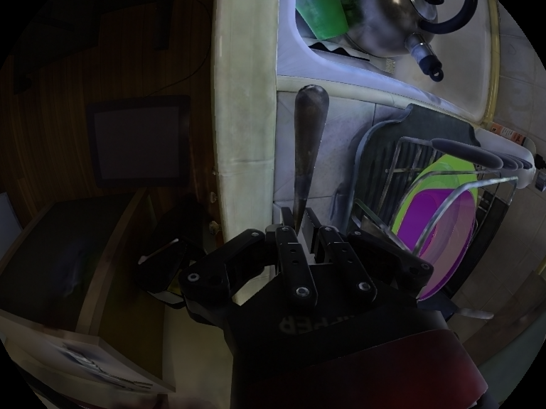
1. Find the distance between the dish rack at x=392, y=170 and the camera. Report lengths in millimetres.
162
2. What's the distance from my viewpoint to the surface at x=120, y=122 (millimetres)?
831
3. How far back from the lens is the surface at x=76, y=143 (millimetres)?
790
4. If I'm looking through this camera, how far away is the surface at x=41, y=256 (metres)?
0.514
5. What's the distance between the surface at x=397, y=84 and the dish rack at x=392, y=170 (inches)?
5.4
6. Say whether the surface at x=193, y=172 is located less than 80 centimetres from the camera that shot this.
no
